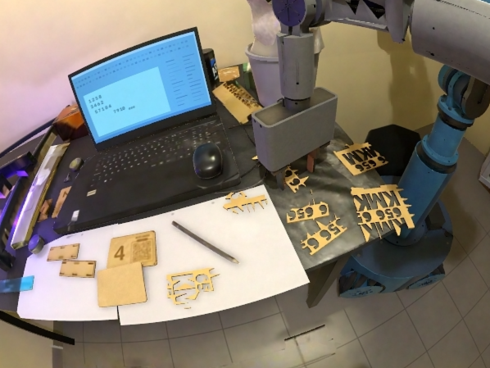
Input: The black mouse @ x=203, y=167 less wide than 4 cm? Reply YES or NO.
Output: NO
Input: When you look at this photo, can you tell me which of the two, the black laptop @ x=128, y=90 or the long tan spiky strip @ x=235, y=202, is positioned farther away from the camera that took it?
Output: The black laptop
